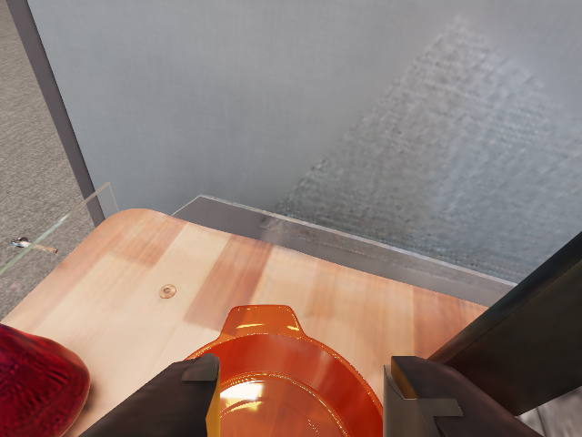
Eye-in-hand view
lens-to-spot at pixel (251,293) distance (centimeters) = 17.6
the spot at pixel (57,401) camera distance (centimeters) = 11.2
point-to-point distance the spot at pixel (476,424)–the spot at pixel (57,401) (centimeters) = 13.3
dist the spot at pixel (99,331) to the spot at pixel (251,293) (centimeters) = 7.5
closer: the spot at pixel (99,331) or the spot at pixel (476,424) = spot at pixel (476,424)
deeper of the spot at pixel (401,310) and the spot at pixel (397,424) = spot at pixel (401,310)
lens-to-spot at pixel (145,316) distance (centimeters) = 15.9
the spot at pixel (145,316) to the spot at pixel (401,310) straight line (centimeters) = 13.7
